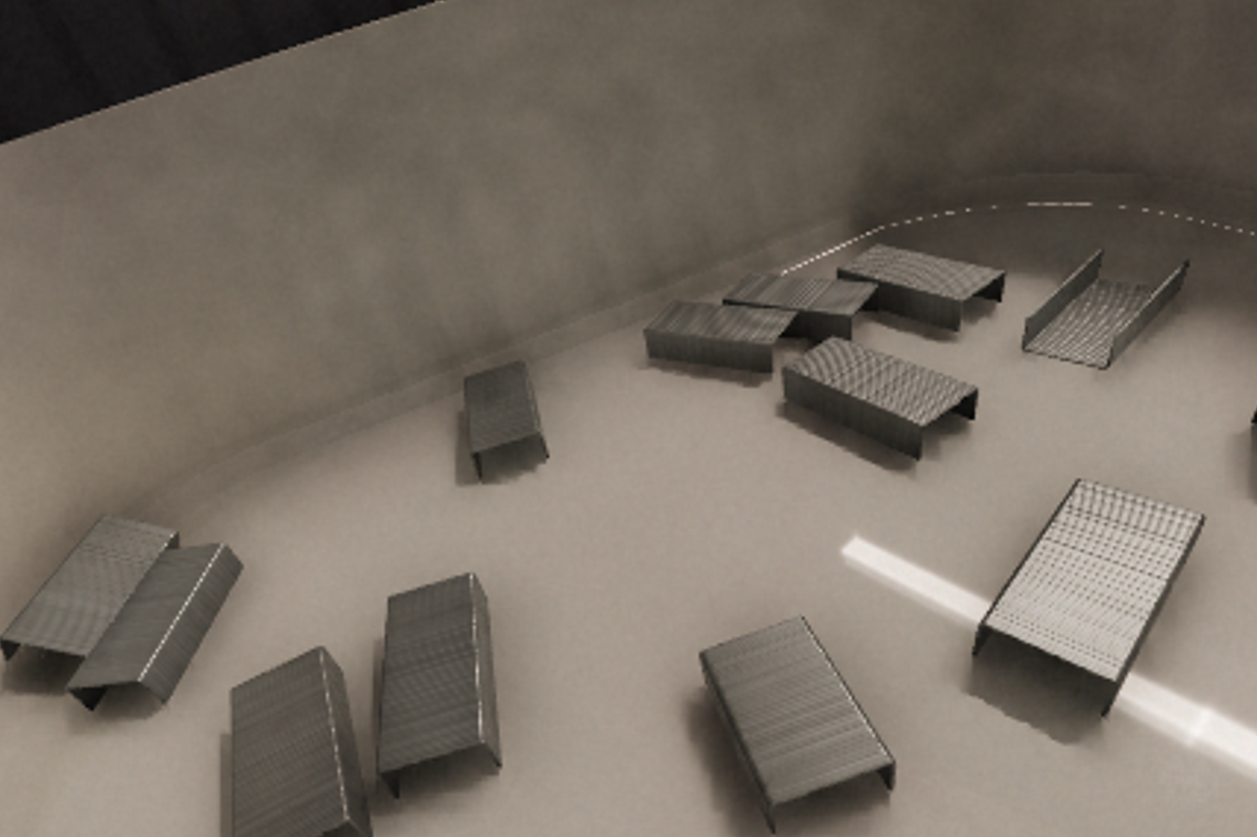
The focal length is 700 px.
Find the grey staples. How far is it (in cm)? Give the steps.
Pixel: (894, 268)
Edges: (837, 270), (968, 299)
Apparent size = √((968 - 837)² + (299 - 270)²) = 134 px
Actual size ≈ 2.6 cm
Depth = focal length × actual size / apparent size = 700 × 2.6 / 134 = 13.6 cm
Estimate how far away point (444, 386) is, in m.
0.15
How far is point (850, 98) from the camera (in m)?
0.15
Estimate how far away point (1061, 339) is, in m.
0.12
